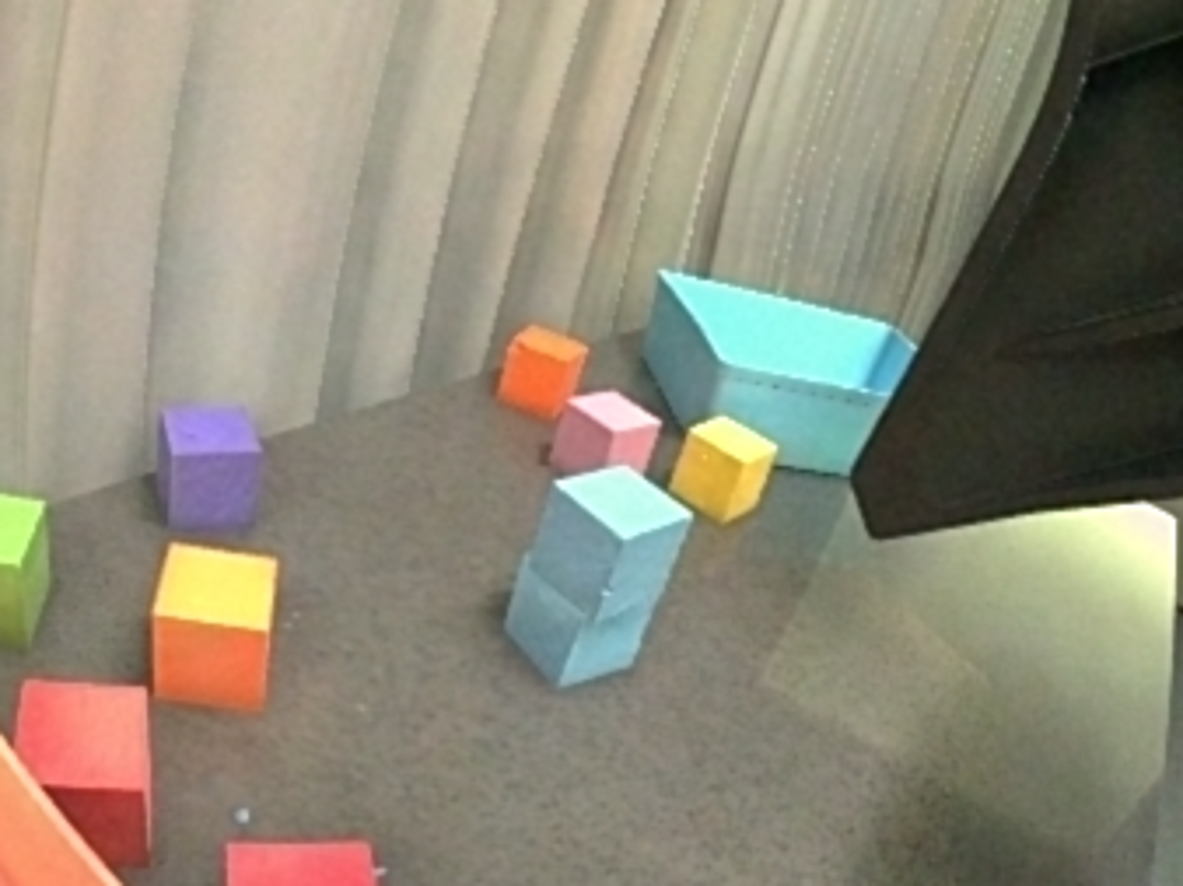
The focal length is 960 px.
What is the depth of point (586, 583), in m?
0.537
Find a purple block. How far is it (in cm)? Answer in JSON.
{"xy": [190, 474], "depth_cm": 54.9}
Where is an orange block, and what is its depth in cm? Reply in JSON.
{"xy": [194, 656], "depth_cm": 43.4}
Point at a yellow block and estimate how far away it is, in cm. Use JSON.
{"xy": [712, 464], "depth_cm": 80.5}
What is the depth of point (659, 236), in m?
1.130
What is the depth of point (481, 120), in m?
0.785
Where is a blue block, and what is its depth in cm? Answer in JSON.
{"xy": [624, 520], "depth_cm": 53.0}
